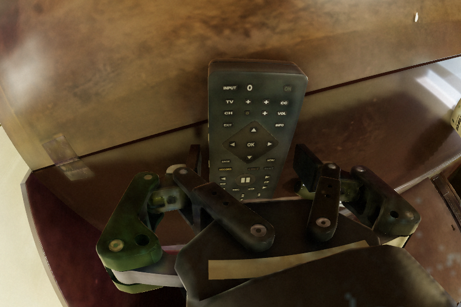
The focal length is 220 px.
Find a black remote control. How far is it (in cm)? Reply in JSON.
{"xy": [238, 100], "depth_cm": 11.6}
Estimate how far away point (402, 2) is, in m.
0.10
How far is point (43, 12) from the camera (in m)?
0.11
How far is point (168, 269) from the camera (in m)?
0.06
